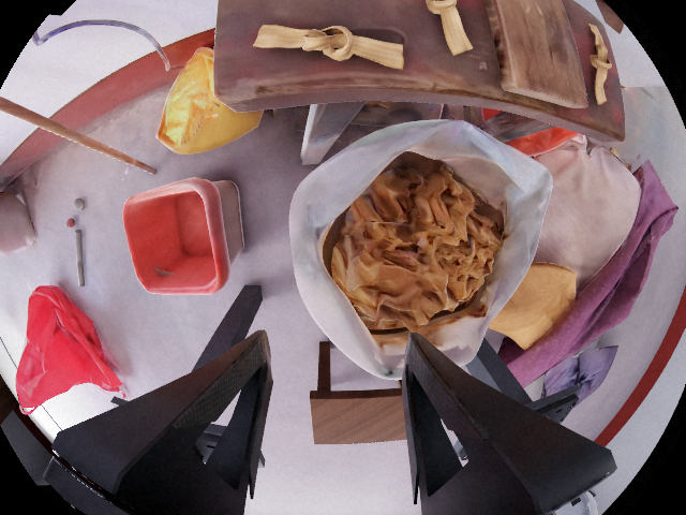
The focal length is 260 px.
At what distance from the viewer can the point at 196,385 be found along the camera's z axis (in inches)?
2.02

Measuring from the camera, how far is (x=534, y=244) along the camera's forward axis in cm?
30.4

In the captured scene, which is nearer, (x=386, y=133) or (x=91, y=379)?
(x=386, y=133)

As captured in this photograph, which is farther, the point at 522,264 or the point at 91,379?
the point at 91,379

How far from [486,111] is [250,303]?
0.666 meters

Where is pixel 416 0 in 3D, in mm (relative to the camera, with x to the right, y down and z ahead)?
(46, -161, 104)

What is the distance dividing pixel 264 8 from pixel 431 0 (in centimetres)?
10.2

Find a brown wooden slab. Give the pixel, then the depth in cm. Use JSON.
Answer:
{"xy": [528, 43], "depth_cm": 9.7}

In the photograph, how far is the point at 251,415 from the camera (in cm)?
7.5

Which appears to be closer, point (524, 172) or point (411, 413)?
point (411, 413)

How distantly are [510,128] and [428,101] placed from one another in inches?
5.80

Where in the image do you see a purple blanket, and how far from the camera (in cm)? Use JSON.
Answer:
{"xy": [604, 297], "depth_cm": 40.6}

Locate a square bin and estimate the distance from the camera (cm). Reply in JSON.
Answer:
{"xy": [173, 260], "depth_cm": 51.1}

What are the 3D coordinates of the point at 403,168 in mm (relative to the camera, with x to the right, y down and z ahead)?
(82, -120, 337)

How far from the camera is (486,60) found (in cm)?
11.7

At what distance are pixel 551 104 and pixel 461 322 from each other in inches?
11.28

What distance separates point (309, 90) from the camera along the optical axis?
5.03 inches

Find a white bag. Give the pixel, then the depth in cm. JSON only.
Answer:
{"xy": [424, 218], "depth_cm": 30.8}

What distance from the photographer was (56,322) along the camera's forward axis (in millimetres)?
556

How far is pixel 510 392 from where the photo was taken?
0.296 metres

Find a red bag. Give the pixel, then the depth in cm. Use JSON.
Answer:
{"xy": [71, 338], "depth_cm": 59.2}

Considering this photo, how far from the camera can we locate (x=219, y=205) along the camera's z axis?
1.321 ft
